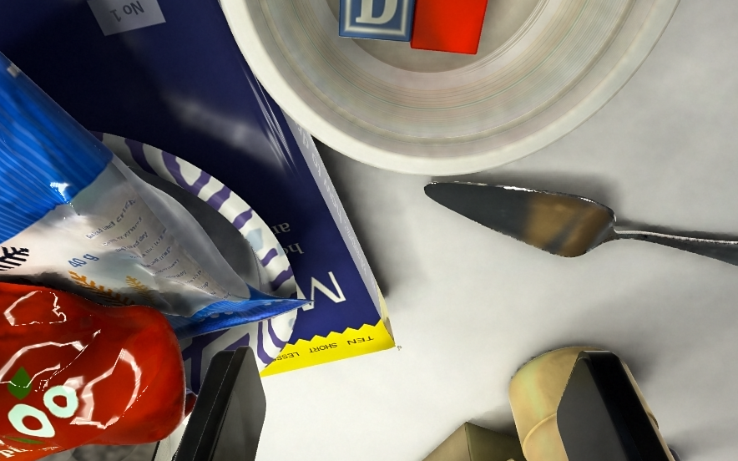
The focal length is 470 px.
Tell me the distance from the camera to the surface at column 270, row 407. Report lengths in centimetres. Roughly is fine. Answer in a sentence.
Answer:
The surface at column 270, row 407 has a depth from the camera of 39 centimetres.
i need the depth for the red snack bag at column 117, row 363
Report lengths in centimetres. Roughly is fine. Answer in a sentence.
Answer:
The distance between the lens and the red snack bag at column 117, row 363 is 17 centimetres.
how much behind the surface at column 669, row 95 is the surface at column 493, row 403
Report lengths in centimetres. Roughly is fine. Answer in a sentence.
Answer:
From the camera, the surface at column 493, row 403 is more distant than the surface at column 669, row 95 by 15 centimetres.
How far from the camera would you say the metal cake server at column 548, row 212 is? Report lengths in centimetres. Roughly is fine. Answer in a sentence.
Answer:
In camera coordinates, the metal cake server at column 548, row 212 has a depth of 26 centimetres.
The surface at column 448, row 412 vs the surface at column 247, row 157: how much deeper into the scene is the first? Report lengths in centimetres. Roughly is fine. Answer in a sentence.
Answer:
The difference in camera distance, the surface at column 448, row 412 minus the surface at column 247, row 157, is 19 centimetres.
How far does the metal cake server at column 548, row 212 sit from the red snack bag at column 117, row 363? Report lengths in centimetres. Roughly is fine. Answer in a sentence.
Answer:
A straight line from the red snack bag at column 117, row 363 to the metal cake server at column 548, row 212 would be 22 centimetres long.
